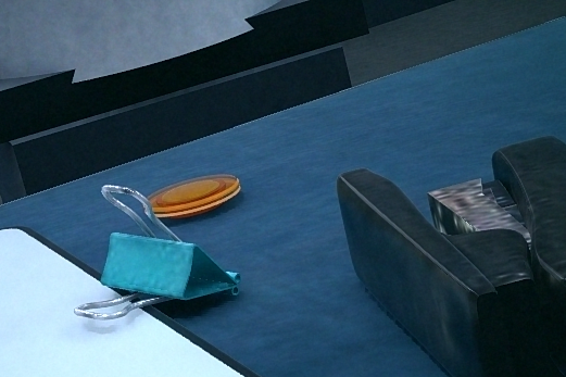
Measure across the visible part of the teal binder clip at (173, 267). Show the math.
Actual span ≈ 3.7 cm
Edges: (107, 252), (239, 283)
Span in pixels = √((239 − 107)² + (283 − 252)²) = 136 px
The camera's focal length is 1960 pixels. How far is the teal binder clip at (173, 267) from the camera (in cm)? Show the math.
Distance from the camera = focal length × actual span ÷ span in pixels = 1960 × 3.7 ÷ 136 = 53.3 cm
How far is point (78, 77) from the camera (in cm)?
78.1
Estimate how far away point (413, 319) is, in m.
0.431
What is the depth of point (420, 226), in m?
0.425
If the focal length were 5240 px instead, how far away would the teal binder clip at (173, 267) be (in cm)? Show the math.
Distance from the camera = focal length × actual span ÷ span in pixels = 5240 × 3.7 ÷ 136 = 142.6 cm
